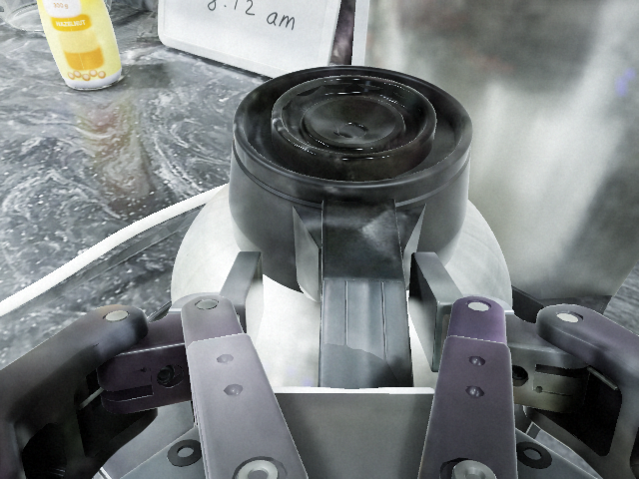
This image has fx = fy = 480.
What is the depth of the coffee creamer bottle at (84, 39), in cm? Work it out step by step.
True span ≈ 7.3 cm
Endpoints: (49, 48), (113, 32)
Span in pixels = √((113 - 49)² + (48 - 32)²) = 66 px
Distance from the camera = focal length × true span / span in pixels = 480 × 7.3 / 66 = 53.1 cm
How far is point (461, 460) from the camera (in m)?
0.061
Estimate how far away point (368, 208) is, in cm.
15.1
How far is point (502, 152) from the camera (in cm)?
26.0
